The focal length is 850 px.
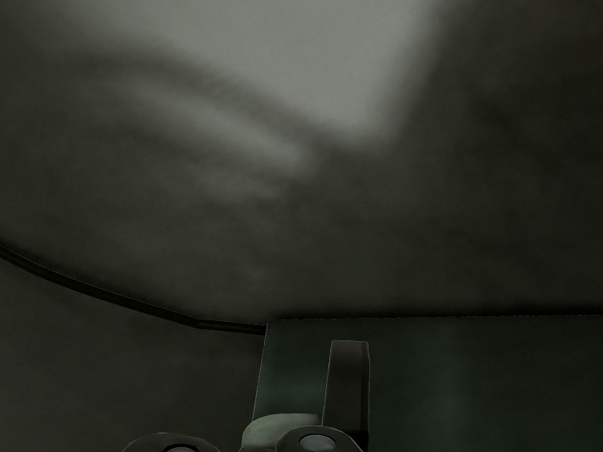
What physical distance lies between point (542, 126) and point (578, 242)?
0.039 m

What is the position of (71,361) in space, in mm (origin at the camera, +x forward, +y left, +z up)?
(263, 72, -42)

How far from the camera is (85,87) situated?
194mm

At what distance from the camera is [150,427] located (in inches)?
11.20

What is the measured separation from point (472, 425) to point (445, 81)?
84mm

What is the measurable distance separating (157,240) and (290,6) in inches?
3.08

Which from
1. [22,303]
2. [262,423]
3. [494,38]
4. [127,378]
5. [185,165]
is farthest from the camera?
[127,378]

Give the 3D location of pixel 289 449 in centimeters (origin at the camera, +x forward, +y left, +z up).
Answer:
(11.4, 0.2, -3.0)

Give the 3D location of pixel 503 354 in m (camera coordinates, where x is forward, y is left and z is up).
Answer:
(0.222, -0.053, -0.034)

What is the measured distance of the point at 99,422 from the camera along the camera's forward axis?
0.933ft

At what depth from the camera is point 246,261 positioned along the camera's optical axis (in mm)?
229

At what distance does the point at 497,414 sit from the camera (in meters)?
0.209

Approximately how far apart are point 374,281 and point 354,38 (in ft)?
0.245

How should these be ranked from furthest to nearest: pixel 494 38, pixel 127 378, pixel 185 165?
pixel 127 378 > pixel 185 165 > pixel 494 38

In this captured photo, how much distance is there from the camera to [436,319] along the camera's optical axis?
23.3 centimetres

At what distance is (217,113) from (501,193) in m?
0.072

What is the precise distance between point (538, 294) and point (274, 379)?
7.5cm

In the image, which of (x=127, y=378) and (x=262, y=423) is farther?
(x=127, y=378)

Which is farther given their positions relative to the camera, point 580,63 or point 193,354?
point 193,354

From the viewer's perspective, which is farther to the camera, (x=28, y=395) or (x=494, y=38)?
(x=28, y=395)

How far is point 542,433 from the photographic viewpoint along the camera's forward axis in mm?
204

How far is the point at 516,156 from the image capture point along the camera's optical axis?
0.655 feet

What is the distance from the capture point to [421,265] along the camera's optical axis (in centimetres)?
22.6
